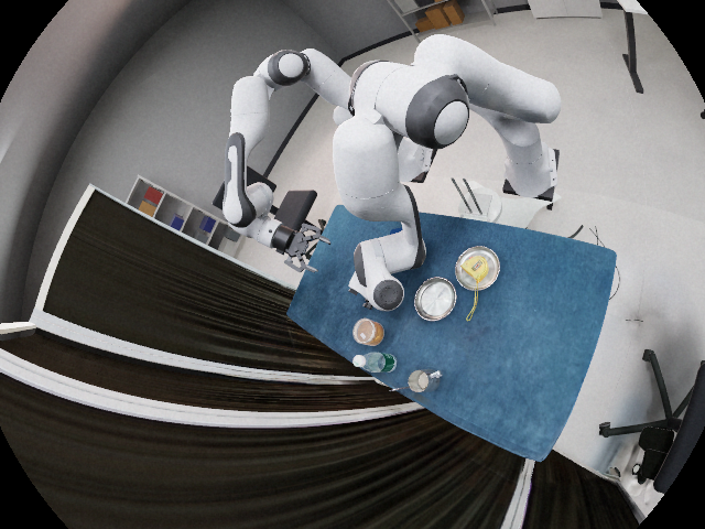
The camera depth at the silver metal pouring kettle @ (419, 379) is 72 cm.
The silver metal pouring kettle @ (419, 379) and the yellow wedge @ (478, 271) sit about 36 cm from each other.
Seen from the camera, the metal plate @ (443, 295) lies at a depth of 78 cm.
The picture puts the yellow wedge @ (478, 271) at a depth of 70 cm.
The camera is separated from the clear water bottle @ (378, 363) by 71 cm.
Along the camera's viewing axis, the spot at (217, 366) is 84 cm out.
